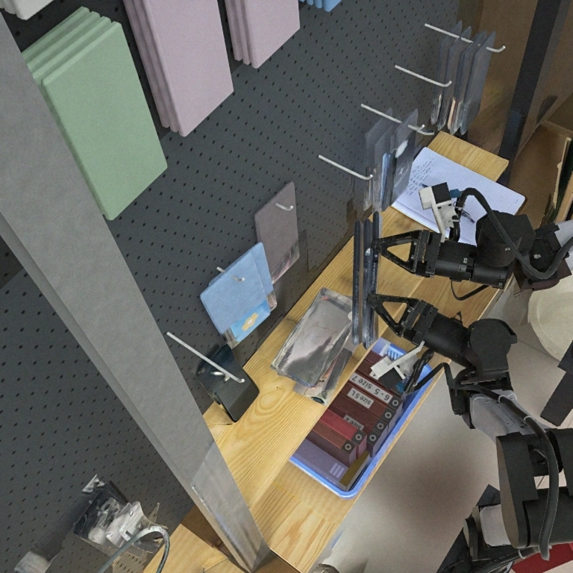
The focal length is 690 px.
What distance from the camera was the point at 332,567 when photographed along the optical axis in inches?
57.33

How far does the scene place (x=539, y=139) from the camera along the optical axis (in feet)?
4.654

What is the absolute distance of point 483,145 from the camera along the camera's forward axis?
1837mm

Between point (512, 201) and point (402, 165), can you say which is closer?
point (402, 165)

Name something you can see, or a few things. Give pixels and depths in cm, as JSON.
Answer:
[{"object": "dark cases", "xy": [365, 235], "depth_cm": 104.5}, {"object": "shiny grey cases", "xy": [322, 329], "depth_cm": 124.9}, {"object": "hanging blue cases", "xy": [233, 318], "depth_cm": 111.4}, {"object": "blue plastic basket", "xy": [358, 485], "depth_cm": 134.9}]

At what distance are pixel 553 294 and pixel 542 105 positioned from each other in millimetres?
623

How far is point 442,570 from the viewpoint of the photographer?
1.087 metres

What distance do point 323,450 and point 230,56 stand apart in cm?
90.7

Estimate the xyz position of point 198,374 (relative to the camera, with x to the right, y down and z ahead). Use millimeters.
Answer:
(-146, 147, 1141)

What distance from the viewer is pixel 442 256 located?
1.036 metres

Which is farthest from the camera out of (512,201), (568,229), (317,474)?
(512,201)

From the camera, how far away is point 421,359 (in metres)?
1.025

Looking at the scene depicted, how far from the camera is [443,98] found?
1.295 metres

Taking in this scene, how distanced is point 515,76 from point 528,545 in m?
1.291

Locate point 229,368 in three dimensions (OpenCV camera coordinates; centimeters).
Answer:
(-9.9, 14.1, 118.3)

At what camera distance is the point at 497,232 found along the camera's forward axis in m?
0.963

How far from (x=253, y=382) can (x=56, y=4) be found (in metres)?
0.799

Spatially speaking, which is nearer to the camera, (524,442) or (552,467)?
(552,467)
